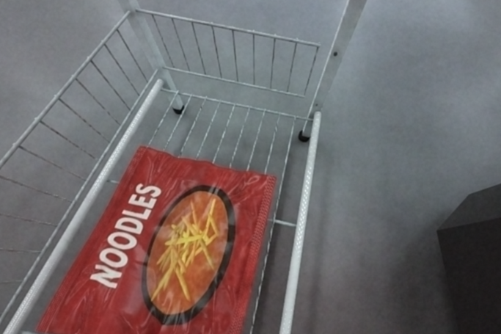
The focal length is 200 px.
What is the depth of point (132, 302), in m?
0.180
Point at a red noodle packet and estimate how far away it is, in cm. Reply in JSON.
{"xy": [160, 292], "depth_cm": 18.2}
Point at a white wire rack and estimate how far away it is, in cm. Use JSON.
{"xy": [322, 92], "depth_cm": 27.7}
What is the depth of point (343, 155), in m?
0.369
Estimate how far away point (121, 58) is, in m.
0.454
